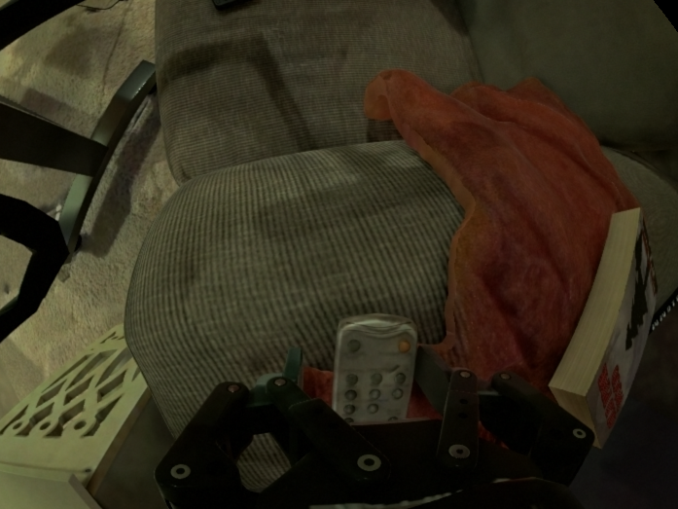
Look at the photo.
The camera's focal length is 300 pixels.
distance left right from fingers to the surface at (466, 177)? right: 78 millimetres
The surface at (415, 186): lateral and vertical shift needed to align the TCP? right: 55 millimetres, up: 106 millimetres
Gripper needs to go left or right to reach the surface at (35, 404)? left
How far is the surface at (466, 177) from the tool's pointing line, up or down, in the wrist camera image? up: 110 millimetres
